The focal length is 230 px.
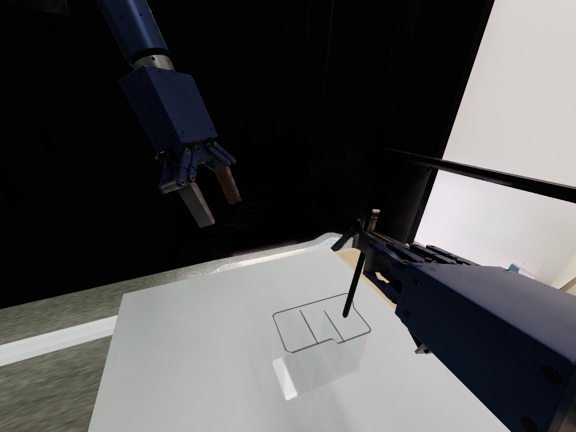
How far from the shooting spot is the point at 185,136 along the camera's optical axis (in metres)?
0.263

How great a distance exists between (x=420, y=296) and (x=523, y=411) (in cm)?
5.8

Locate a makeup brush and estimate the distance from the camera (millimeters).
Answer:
[350, 297], 289 millimeters

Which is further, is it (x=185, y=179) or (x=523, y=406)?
(x=185, y=179)

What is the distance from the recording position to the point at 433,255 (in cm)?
19.0

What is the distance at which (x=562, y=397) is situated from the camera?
0.077 metres

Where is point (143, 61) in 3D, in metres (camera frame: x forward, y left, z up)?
(0.249, 0.159, 0.170)

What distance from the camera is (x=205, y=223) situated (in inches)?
11.40

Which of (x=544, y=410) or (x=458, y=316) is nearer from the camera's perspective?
(x=544, y=410)

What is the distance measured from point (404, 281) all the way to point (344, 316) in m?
0.169

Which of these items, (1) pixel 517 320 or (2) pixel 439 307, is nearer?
(1) pixel 517 320

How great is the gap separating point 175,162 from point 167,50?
128 millimetres

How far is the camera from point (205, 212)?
281 millimetres

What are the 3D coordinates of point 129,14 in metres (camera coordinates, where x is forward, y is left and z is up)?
(0.234, 0.164, 0.208)

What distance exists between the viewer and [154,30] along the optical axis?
0.818ft

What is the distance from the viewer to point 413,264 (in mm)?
147

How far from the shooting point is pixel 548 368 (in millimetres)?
80
